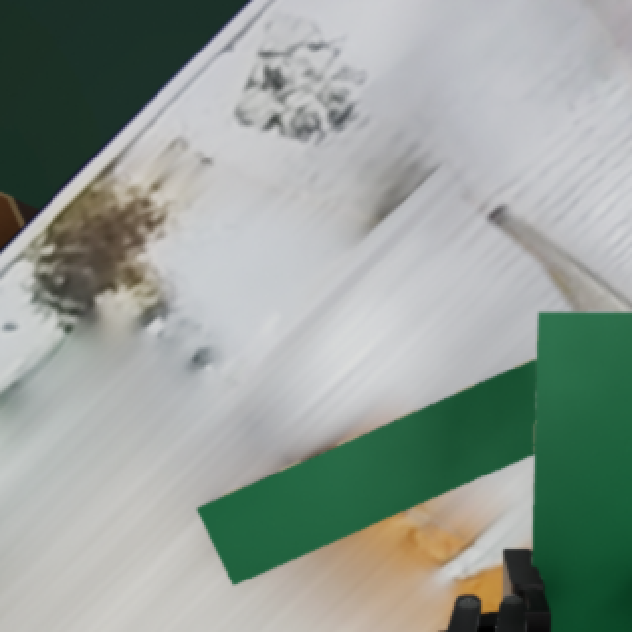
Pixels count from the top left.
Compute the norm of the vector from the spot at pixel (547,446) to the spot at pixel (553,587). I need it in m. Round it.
0.04 m.
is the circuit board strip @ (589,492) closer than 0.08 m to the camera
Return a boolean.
False
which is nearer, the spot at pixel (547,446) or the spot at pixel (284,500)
The spot at pixel (547,446).
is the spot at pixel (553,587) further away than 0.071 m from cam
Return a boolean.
True
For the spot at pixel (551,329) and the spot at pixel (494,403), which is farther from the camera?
The spot at pixel (494,403).
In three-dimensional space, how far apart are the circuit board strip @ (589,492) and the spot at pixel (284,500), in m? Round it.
0.12 m.
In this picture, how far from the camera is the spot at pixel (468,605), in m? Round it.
0.16 m.
